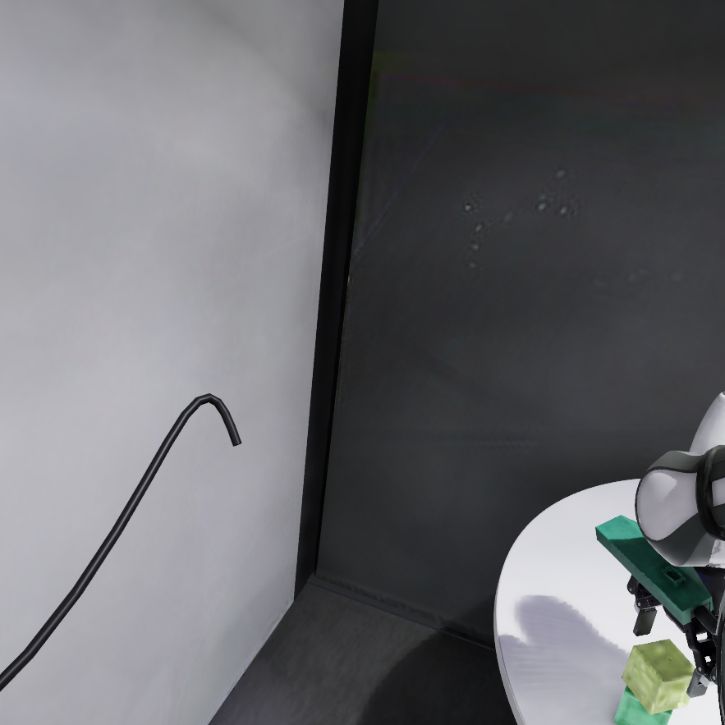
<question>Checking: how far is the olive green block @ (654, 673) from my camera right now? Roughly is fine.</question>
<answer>Approximately 3 feet.</answer>
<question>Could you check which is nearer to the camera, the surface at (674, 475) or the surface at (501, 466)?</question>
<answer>The surface at (674, 475).</answer>
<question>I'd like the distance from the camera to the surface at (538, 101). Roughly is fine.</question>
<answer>Approximately 5 feet.</answer>
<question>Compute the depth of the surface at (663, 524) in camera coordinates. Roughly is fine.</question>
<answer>Approximately 2 feet.</answer>
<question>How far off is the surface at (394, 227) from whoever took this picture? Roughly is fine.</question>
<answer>Approximately 5 feet.</answer>
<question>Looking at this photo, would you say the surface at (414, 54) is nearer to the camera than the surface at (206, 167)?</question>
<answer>No.</answer>
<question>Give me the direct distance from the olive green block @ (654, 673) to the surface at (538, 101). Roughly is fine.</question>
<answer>Approximately 4 feet.</answer>
